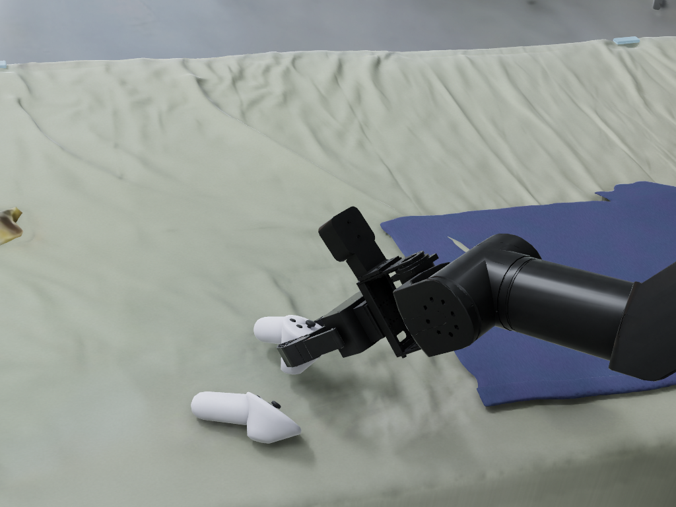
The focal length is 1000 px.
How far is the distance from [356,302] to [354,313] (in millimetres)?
15

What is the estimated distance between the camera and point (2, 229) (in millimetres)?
1474

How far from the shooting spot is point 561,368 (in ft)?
4.394

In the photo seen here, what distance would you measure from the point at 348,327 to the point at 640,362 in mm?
392

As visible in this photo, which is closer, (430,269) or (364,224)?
(430,269)

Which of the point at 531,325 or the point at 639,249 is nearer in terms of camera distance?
the point at 531,325

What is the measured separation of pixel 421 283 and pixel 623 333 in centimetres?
21.8

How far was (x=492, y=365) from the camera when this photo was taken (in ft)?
4.363

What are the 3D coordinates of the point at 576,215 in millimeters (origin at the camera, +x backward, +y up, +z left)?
(-1666, 63, -397)

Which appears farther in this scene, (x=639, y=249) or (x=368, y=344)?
(x=639, y=249)

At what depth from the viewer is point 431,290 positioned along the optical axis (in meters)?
0.969

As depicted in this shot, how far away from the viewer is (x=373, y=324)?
1.126 m

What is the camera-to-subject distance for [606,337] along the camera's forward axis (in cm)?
88.4

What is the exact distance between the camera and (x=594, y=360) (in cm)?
136.1

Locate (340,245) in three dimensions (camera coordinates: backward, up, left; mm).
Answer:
(-1107, 8, -3)

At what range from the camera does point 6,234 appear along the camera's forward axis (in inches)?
57.95
